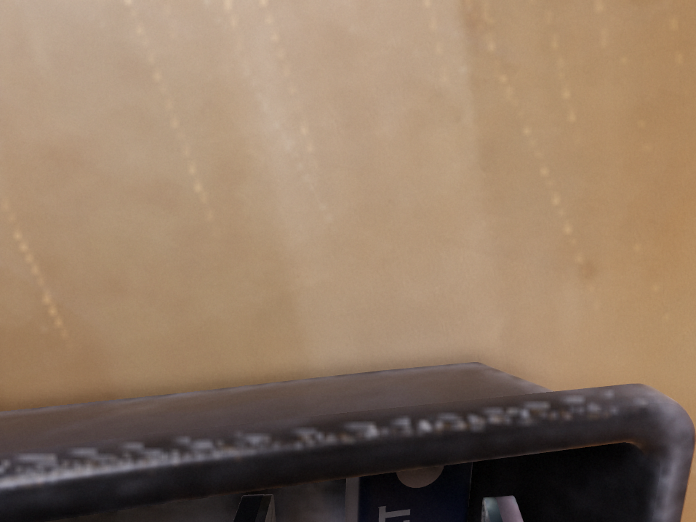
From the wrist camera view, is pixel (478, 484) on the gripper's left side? No.
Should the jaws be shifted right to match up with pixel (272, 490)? No.
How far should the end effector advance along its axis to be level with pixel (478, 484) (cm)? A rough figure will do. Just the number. 2
